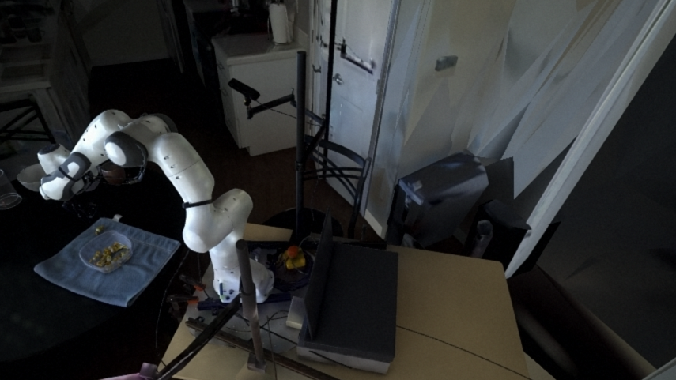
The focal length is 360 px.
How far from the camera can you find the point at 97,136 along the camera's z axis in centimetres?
104.9

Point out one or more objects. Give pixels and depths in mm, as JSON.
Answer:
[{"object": "blue towel", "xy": [118, 284], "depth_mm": 1339}, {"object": "clear glass mug", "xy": [11, 197], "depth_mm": 1598}, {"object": "dark grey machine", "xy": [366, 328], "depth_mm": 1168}, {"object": "chair", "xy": [8, 106], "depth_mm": 2102}, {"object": "clear container", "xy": [112, 235], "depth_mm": 1457}]

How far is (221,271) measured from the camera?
123.3 centimetres

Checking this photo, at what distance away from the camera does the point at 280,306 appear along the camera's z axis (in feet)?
4.37

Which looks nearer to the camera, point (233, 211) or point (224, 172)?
point (233, 211)

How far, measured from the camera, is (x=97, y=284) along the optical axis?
1.33m

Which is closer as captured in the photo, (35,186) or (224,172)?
(35,186)

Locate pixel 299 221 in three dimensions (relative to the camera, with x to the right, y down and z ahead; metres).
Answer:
(-0.164, 0.134, 1.516)

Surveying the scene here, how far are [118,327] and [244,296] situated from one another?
1.58 metres

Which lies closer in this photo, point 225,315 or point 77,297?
point 225,315

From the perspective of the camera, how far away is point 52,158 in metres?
1.21

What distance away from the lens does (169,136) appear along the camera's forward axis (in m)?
1.01

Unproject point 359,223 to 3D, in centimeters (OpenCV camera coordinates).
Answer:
(15.7, 25.8, 273.0)

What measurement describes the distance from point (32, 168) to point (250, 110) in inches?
45.26

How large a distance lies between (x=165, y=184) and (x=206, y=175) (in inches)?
34.22

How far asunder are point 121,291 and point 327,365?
0.80 m

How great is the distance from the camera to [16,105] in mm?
2116

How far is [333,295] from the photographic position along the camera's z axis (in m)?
1.25
